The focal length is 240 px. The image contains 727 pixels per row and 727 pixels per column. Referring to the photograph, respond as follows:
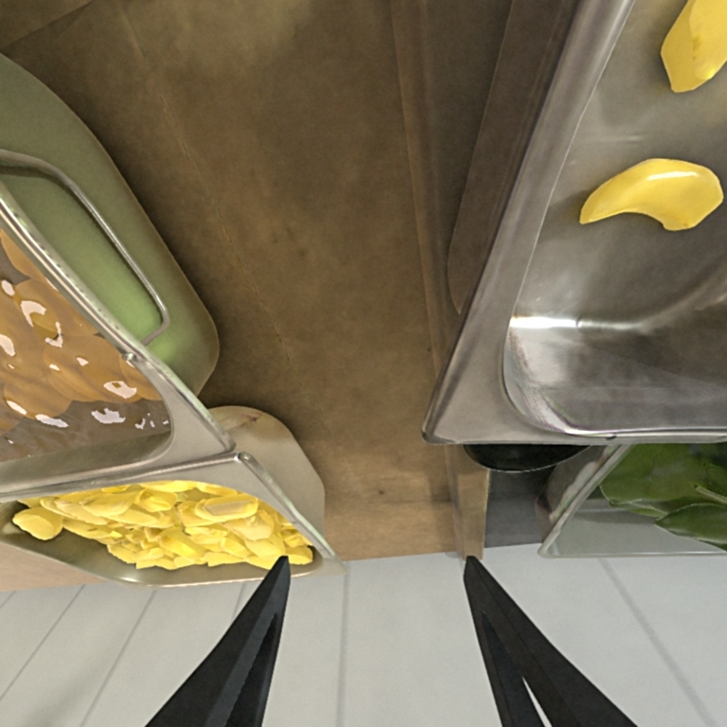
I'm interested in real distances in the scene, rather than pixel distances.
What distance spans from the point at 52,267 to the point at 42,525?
0.334m

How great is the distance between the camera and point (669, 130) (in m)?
0.132

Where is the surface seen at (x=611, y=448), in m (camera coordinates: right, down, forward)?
(0.246, 0.084, 0.238)

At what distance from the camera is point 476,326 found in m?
0.085

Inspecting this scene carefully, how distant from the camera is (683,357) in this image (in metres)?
0.175

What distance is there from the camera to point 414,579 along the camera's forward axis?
49.6cm

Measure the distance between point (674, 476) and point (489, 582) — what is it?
31.9 centimetres

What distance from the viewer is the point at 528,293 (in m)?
0.183

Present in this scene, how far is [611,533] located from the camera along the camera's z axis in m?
0.372

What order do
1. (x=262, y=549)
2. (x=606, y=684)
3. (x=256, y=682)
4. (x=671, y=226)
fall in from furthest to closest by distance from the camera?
(x=606, y=684) → (x=262, y=549) → (x=671, y=226) → (x=256, y=682)

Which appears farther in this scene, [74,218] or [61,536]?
[61,536]

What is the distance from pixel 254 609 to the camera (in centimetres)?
7.1

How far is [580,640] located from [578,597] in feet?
0.187

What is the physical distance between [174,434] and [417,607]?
56.8 centimetres

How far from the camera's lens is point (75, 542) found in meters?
0.295

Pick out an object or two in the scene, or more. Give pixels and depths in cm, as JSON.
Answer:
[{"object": "potato wedge", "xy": [220, 506], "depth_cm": 22.0}]

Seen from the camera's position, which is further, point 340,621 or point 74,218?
point 340,621

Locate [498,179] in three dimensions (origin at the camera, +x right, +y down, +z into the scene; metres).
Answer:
(0.052, -0.071, 0.093)
